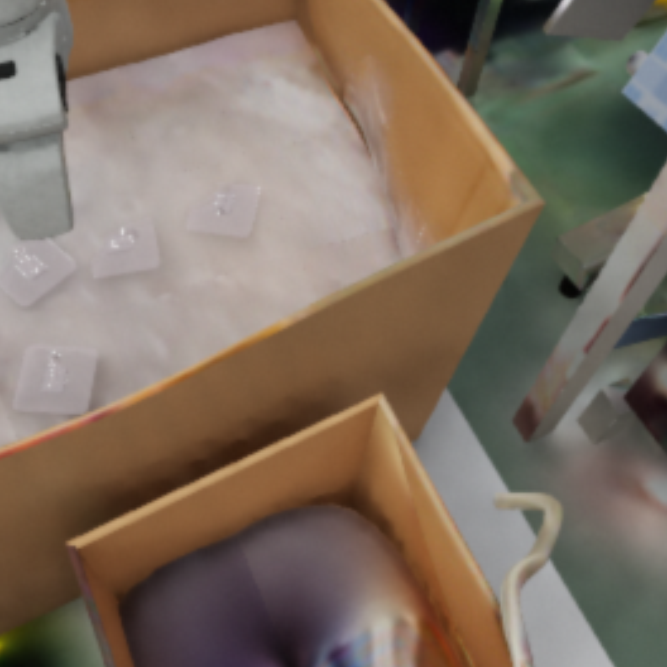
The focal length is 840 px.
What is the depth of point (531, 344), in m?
1.580
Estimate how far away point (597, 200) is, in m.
1.751
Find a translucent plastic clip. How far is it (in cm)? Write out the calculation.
Location: (132, 238)
Opposite edges: (96, 253), (156, 242)
Size in the image = √((156 - 96)² + (253 - 242)²) = 61 px
Real size ≈ 5.2 cm
Depth = focal length × real size / size in the image = 840 × 5.2 / 61 = 71.6 cm
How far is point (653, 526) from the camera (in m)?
1.415
